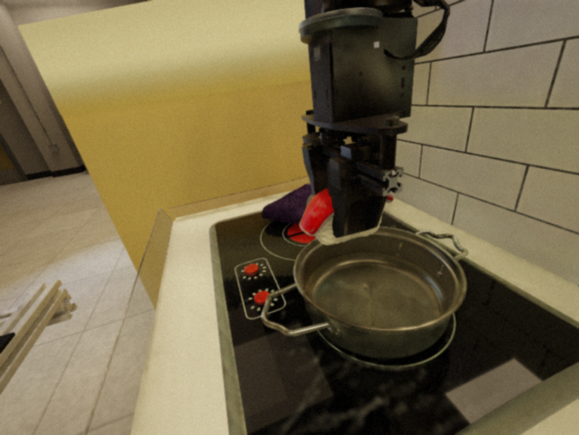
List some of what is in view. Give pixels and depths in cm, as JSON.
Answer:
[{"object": "round metal container", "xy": [418, 279], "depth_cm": 18.5}]

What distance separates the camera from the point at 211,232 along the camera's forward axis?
0.978ft

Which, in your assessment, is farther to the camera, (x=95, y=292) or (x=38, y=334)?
(x=95, y=292)

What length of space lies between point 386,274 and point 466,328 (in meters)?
0.06

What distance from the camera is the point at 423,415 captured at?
115mm

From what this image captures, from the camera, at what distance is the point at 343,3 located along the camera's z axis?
10.8 centimetres

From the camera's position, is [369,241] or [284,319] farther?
[369,241]

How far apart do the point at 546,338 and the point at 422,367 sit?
2.79 inches

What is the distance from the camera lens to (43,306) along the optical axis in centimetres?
24.1

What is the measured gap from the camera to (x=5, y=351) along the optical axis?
0.637 feet

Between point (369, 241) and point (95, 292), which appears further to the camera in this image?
point (95, 292)

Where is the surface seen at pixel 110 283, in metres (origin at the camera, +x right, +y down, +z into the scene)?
(-0.975, 0.359, 1.405)

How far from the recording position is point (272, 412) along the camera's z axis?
0.404 ft

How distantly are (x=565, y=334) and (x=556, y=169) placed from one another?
0.334 feet

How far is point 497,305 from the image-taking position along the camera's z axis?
0.529 feet

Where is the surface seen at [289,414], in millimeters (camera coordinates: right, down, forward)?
(0, 93, 121)

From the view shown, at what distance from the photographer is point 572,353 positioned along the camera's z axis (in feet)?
0.43

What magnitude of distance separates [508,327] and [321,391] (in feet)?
0.37
